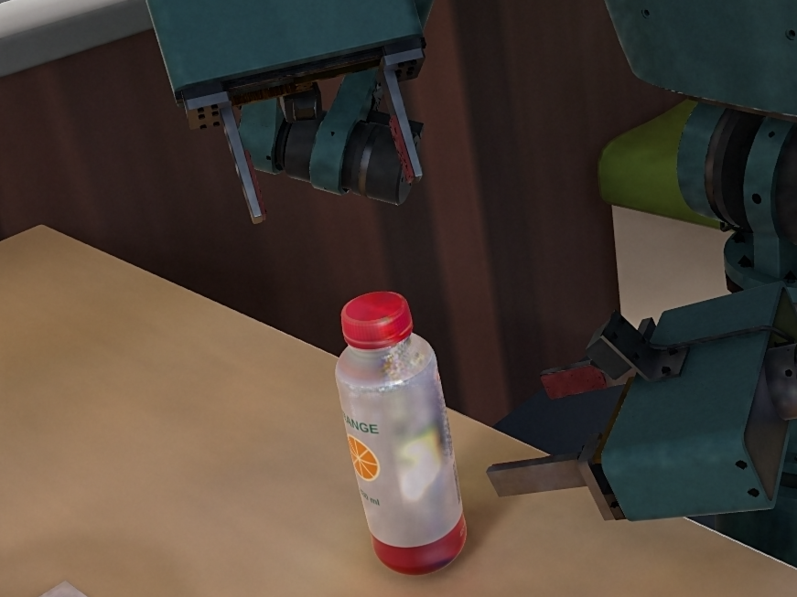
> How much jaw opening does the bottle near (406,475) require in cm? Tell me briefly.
Approximately 6.1 centimetres.
